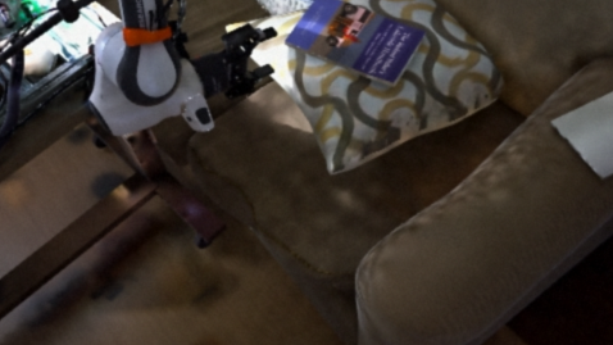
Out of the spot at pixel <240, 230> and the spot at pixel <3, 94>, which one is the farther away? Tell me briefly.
the spot at pixel <240, 230>

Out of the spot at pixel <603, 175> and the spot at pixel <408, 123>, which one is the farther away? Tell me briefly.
the spot at pixel <408, 123>

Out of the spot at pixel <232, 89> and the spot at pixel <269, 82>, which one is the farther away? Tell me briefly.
the spot at pixel <269, 82>

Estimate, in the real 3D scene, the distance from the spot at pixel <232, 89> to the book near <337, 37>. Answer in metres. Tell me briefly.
Just about 0.24 metres.

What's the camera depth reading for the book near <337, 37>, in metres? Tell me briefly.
1.34 metres or so.

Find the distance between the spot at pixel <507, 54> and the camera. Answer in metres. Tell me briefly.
It's roughly 1.39 metres from the lens.

